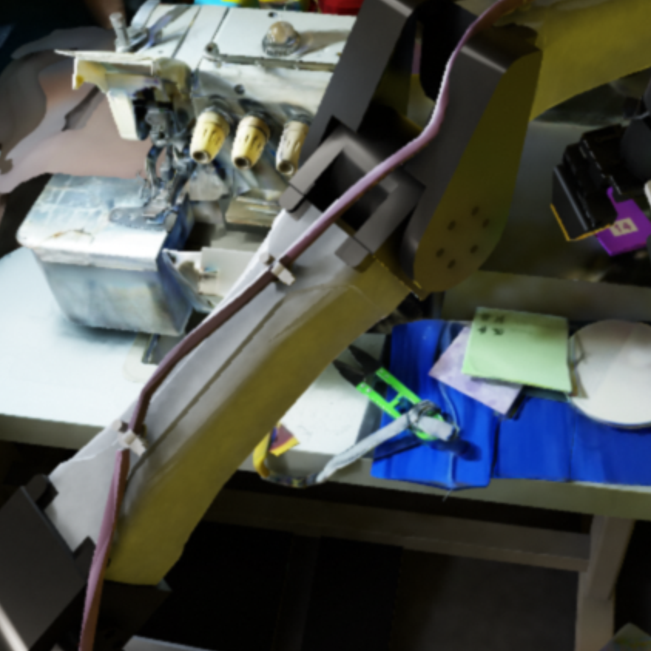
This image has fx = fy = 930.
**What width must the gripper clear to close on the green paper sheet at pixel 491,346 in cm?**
My estimate is 7.5 cm.

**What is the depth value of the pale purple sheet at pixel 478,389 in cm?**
Roughly 68.1 cm from the viewpoint.

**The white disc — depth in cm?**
69.0 cm, roughly.

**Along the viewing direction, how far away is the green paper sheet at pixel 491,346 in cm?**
Roughly 69.8 cm.

